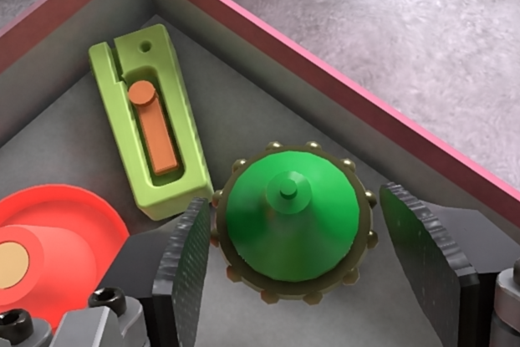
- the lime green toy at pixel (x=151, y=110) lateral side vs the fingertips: Left
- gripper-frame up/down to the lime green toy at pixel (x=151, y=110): 2.1 centimeters up
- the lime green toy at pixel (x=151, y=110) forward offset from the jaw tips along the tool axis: 4.5 centimeters
